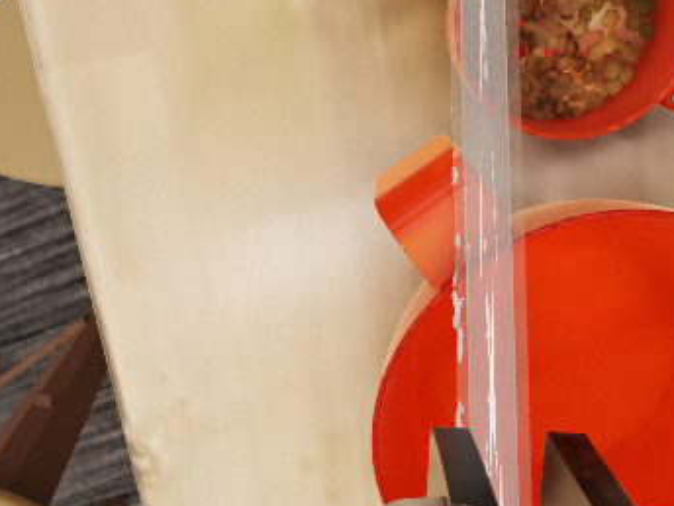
farther from camera: pixel column 44, row 157 than pixel column 124, row 269? Write 1 for yes and 0 for no.
Answer:
1
Compute the depth of pixel column 594, row 434 in camera coordinates. Answer in centimeters. Just the number.
Answer:
33.0
Need depth of pixel column 545, row 120 from the camera. Answer in centimeters. Just the number.
Answer:
29.8
distance from camera to pixel column 196, row 104 in centimeters? Just the number.
Answer:
30.4
distance from camera to pixel column 559, row 189 in centimeters? Just the number.
Answer:
30.9
Give me the direct distance from pixel column 44, row 157 to pixel column 559, row 189. Answer in centimeters. Just the number.
Answer:
44.4
